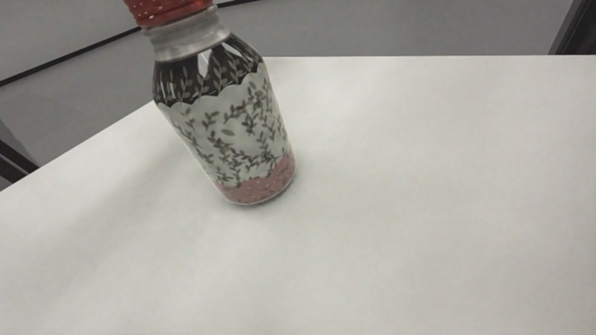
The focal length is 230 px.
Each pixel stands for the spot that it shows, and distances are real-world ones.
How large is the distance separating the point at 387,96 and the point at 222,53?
0.176 m

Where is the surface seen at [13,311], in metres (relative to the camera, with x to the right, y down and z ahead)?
(-0.189, 0.095, 0.153)

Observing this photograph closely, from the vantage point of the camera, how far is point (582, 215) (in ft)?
0.377

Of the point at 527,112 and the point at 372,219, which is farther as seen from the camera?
the point at 527,112

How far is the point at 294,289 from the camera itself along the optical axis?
0.122 m

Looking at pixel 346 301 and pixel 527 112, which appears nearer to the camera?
pixel 346 301

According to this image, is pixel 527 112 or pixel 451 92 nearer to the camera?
pixel 527 112

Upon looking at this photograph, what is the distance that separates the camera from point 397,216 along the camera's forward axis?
0.138 m

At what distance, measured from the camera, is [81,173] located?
26.7cm

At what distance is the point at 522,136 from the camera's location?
15.8cm

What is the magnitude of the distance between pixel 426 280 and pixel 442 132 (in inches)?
4.58

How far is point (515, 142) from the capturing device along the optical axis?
156 mm

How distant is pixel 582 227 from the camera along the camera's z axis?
0.111m

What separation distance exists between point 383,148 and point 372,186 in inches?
1.56

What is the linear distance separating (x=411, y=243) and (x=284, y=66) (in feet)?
1.039

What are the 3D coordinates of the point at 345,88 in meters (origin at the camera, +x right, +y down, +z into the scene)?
(0.054, -0.091, 0.265)

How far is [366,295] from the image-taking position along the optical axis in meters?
0.112

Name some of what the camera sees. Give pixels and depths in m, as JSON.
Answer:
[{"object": "red-capped bottle", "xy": [212, 82], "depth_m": 0.107}]
